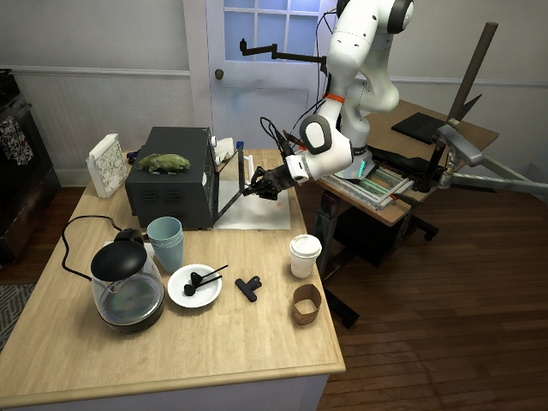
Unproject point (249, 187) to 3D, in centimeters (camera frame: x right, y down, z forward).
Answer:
(-7.6, -5.5, 101.9)

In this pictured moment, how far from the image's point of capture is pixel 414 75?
239.9 centimetres

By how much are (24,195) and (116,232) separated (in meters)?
1.476

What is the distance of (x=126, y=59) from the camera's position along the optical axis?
2109mm

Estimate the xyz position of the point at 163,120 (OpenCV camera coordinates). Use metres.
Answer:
(-0.811, -0.623, 2.396)

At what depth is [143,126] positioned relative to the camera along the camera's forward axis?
2.408m

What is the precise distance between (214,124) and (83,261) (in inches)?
66.07

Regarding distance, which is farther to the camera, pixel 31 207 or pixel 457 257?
pixel 457 257

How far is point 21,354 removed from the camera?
2.493 feet

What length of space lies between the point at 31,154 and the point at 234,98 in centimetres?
134.7

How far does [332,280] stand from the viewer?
209.2 centimetres

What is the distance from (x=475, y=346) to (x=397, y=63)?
187.5cm

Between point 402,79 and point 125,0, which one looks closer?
point 125,0

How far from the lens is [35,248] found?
6.987ft

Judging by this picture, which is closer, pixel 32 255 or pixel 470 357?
pixel 470 357

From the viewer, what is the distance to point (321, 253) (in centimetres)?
168.3

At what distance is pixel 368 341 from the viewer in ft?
5.878
